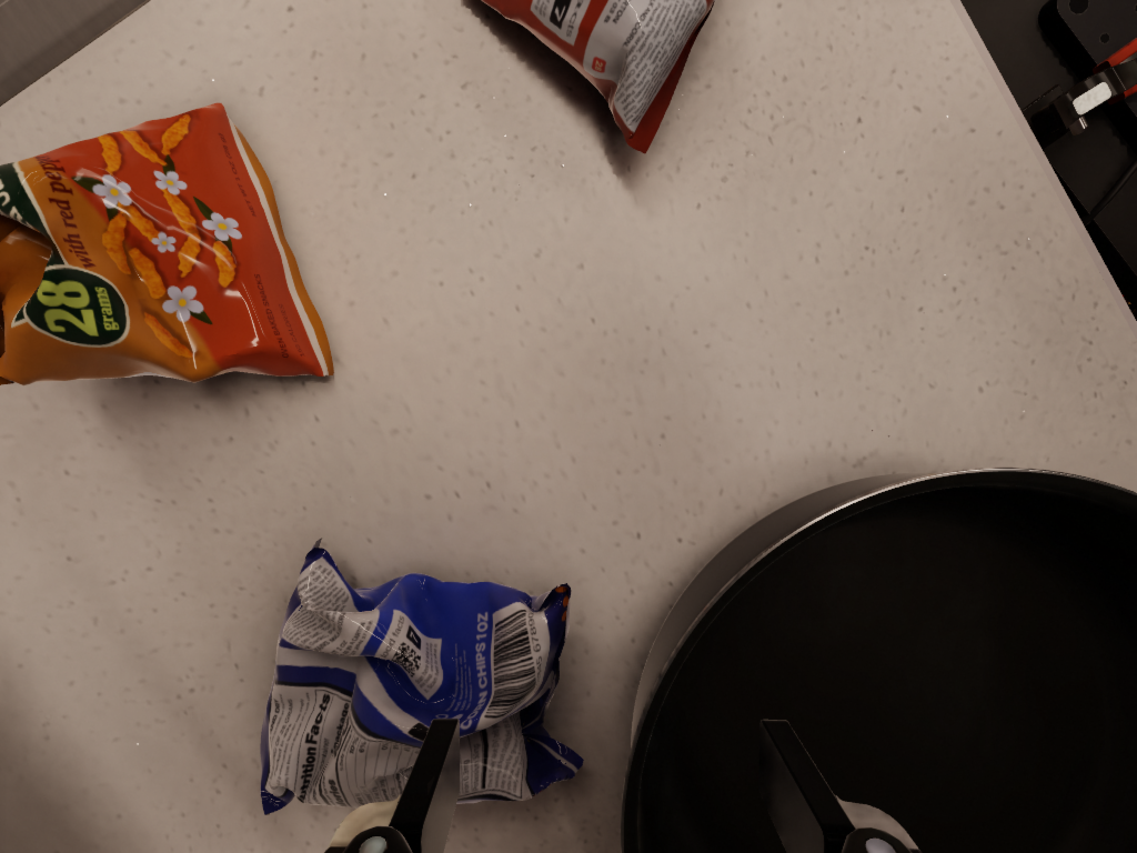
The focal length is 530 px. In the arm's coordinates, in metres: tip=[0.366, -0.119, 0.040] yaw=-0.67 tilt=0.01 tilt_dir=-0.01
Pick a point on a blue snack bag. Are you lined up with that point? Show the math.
Blue snack bag: pixel (353, 729)
Going straight down, the gripper lands at: (589, 589)
Error right in the image ≈ -0.094 m
Error up in the image ≈ -0.035 m
Image right, in the arm's axes = (cos(yaw), sin(yaw)) = (cos(-0.67), sin(-0.67)) = (0.784, -0.621)
Image up, in the arm's axes = (-sin(yaw), cos(yaw)) = (0.621, 0.784)
Move = error right × image right + error up × image up = -0.094 × (0.784, -0.621) + (-0.035) × (0.621, 0.784) = (-0.095, 0.031) m
Goal = tip + move = (0.366, -0.119) + (-0.095, 0.031) = (0.271, -0.088) m
Distance to move = √((-0.095)² + 0.031²) = 0.100 m
Lined up (within 0.02 m)? 0.100 ≥ 0.02, so no
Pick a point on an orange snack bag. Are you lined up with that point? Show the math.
Orange snack bag: pixel (179, 212)
Going straight down, the gripper lands at: (589, 589)
Error right in the image ≈ -0.160 m
Error up in the image ≈ 0.164 m
Image right, in the arm's axes = (cos(yaw), sin(yaw)) = (cos(-0.67), sin(-0.67)) = (0.784, -0.621)
Image up, in the arm's axes = (-sin(yaw), cos(yaw)) = (0.621, 0.784)
Move = error right × image right + error up × image up = -0.160 × (0.784, -0.621) + 0.164 × (0.621, 0.784) = (-0.024, 0.228) m
Goal = tip + move = (0.366, -0.119) + (-0.024, 0.228) = (0.342, 0.109) m
Distance to move = √((-0.024)² + 0.228²) = 0.229 m
Lined up (within 0.02 m)? 0.229 ≥ 0.02, so no
